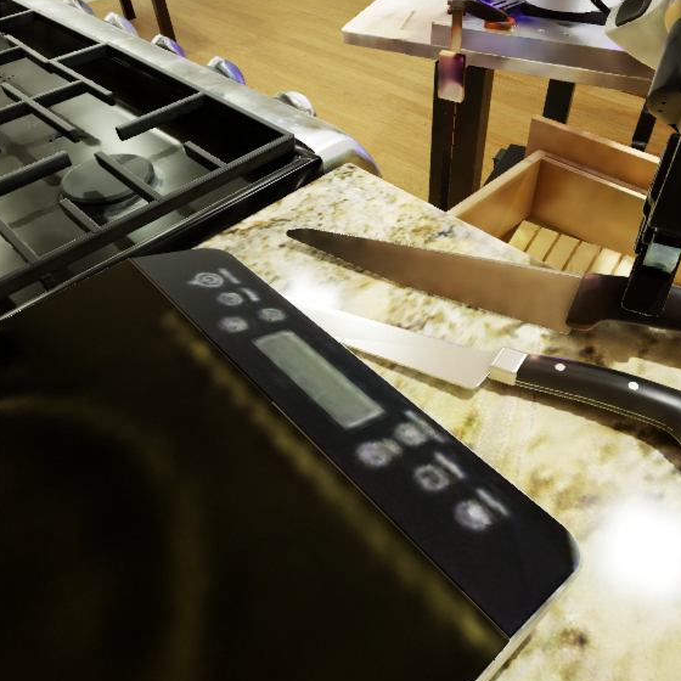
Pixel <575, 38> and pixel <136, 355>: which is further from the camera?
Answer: pixel <575, 38>
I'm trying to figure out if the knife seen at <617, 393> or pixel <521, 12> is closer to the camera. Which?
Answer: knife seen at <617, 393>
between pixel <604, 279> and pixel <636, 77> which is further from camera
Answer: pixel <636, 77>
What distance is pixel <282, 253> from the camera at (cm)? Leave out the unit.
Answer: 44.3
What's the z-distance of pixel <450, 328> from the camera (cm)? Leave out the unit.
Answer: 37.5
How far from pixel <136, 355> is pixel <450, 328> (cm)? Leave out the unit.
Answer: 19.5
